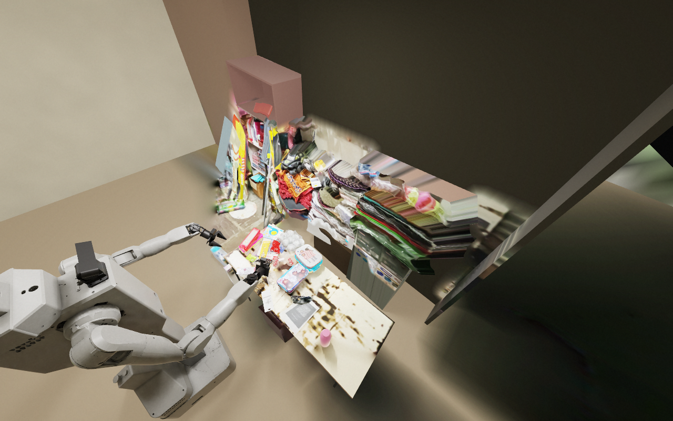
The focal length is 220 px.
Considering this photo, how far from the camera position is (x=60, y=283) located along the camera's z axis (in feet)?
2.861

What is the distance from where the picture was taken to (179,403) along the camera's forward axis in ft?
5.043

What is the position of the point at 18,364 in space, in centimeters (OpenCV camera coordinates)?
(-114.9, 55.7, 80.8)

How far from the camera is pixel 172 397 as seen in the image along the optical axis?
150.1 cm

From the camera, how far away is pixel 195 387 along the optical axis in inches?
64.52

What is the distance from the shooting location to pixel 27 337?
0.731m

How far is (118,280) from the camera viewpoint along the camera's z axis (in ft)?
3.056

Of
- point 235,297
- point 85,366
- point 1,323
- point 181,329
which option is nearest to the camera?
point 1,323

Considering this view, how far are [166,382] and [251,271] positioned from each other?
0.877 meters

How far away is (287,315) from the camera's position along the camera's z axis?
151.5cm

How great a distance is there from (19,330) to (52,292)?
140mm

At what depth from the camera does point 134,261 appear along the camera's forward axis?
142.7 cm

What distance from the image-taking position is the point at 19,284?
784 mm

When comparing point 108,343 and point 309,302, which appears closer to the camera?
point 108,343

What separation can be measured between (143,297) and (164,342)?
0.773ft

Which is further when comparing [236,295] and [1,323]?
[236,295]

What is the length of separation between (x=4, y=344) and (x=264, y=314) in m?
1.306

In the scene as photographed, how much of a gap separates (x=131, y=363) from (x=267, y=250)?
3.272ft

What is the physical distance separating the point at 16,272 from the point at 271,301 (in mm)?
1115

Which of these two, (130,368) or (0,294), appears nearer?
(0,294)

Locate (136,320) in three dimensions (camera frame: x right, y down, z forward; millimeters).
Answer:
(-945, 521, 1057)

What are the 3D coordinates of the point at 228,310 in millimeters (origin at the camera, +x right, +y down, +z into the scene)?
(-627, 581, 1305)

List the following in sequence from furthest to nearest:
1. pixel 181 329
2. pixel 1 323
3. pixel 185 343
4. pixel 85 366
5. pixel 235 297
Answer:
pixel 181 329, pixel 235 297, pixel 185 343, pixel 85 366, pixel 1 323
